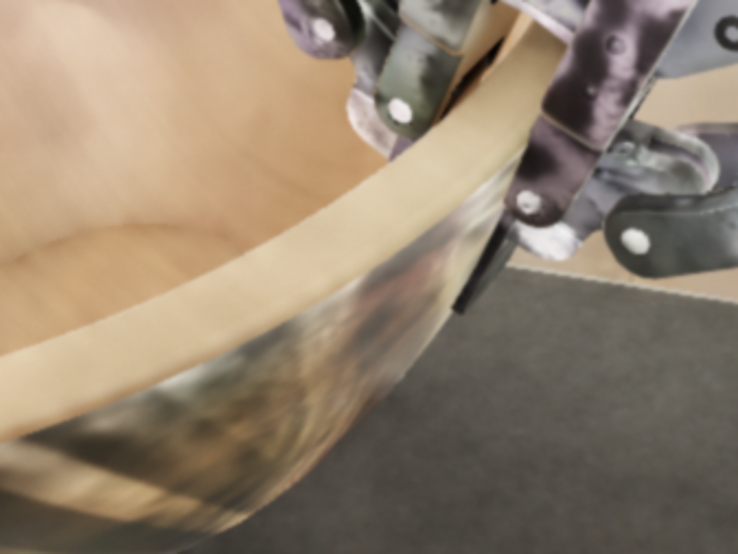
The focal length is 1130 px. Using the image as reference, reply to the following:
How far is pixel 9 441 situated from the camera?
0.148m

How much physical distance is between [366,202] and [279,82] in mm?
212

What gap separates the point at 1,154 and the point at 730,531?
0.962 feet

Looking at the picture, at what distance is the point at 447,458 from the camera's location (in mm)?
438

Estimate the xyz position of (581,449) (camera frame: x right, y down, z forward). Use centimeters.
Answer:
(8.3, 6.7, 43.9)

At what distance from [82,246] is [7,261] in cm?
2.6

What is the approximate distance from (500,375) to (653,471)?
74 mm

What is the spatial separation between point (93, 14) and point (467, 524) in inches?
8.92

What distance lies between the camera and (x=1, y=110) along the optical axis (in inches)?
15.38

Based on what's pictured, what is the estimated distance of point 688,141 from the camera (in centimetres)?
18.7

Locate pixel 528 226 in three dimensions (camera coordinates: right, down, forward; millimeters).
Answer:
(28, -9, 200)

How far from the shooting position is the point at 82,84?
394mm

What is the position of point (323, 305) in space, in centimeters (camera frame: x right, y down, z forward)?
(-0.7, 0.4, 16.2)

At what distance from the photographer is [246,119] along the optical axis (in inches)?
15.03

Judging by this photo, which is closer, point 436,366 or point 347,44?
point 347,44

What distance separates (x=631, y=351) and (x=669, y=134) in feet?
0.972

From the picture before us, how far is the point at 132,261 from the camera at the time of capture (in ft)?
1.257

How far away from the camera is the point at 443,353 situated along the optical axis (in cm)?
47.7

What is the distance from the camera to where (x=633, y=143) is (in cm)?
18.8
